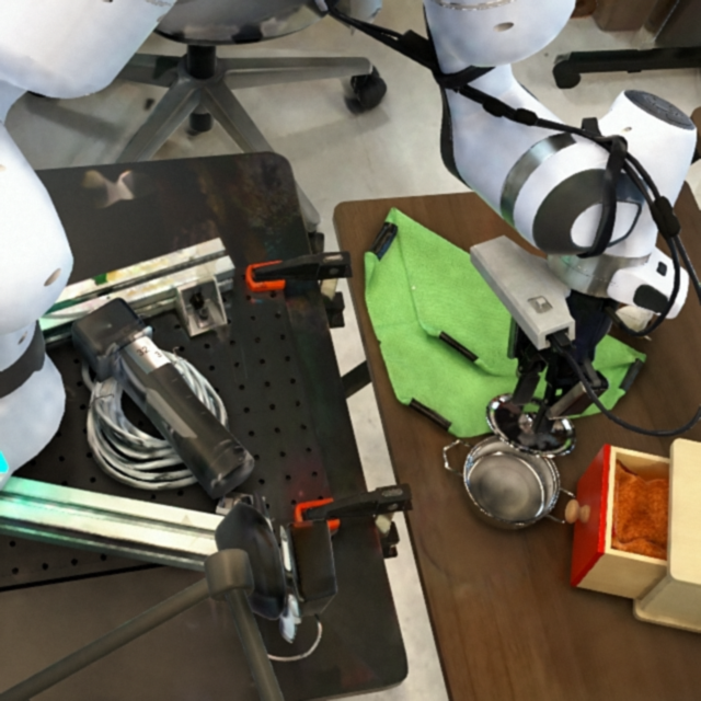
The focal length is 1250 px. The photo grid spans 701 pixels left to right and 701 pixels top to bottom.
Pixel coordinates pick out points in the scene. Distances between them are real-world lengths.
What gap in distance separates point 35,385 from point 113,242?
281 millimetres

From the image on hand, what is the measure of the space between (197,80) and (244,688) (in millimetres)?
1371

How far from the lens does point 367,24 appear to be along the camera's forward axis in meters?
1.009

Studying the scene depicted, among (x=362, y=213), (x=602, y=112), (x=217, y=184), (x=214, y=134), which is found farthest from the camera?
(x=602, y=112)

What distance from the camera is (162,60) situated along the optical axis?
87.73 inches

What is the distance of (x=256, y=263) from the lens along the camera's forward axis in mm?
1295

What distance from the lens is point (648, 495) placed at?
120.5 cm

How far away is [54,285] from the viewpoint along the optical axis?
787mm

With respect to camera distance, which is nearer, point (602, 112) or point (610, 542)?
point (610, 542)

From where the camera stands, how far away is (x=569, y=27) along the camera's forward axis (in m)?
2.648

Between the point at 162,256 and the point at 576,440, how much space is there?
47.2 centimetres

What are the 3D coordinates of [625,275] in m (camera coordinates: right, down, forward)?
(0.247, -0.067, 1.119)

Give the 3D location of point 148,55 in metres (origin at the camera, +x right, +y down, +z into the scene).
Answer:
(-0.363, -0.530, 2.240)

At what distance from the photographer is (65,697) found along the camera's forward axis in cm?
104.2

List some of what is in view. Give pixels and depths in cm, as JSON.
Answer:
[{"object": "steel pot", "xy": [502, 483], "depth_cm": 127.7}, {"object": "wooden box", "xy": [620, 572], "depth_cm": 117.6}, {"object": "black cylinder", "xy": [136, 356], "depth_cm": 113.5}]

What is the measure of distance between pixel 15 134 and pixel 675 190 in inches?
60.55

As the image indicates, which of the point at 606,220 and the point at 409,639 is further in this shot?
the point at 409,639

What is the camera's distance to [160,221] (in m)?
1.305
